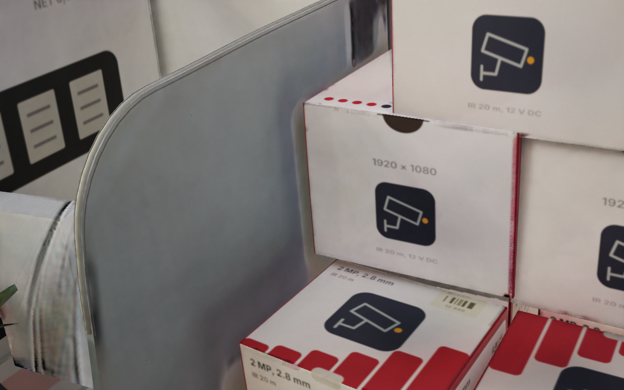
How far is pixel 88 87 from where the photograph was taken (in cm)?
53.5

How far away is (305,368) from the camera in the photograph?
359 millimetres

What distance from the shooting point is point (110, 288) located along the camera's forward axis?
324 mm

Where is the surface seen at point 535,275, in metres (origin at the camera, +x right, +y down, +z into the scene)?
(0.107, 0.039, 0.384)

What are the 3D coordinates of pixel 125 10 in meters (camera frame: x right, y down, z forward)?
(-0.130, -0.128, 0.553)

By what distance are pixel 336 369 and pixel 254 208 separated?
0.094m

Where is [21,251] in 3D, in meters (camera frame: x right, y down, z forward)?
(-0.158, 0.031, 0.432)

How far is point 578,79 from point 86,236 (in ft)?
0.687

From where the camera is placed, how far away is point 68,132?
20.75 inches

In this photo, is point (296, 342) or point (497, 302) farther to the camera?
point (497, 302)

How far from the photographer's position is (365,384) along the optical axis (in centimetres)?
34.7

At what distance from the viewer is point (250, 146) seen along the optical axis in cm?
39.2

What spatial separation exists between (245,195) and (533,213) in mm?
139

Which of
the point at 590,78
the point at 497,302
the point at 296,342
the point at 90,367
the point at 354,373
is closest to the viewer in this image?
the point at 590,78

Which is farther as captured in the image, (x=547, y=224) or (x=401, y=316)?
(x=401, y=316)

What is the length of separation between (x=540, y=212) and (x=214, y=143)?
0.154 m

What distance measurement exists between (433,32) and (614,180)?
0.102m

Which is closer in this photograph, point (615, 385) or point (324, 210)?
point (615, 385)

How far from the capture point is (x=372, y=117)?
39.1 cm

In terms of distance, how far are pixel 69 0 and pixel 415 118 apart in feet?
0.842

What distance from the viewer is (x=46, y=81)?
0.503 m

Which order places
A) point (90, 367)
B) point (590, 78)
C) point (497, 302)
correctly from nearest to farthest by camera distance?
1. point (590, 78)
2. point (497, 302)
3. point (90, 367)

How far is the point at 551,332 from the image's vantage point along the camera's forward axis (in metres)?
0.375
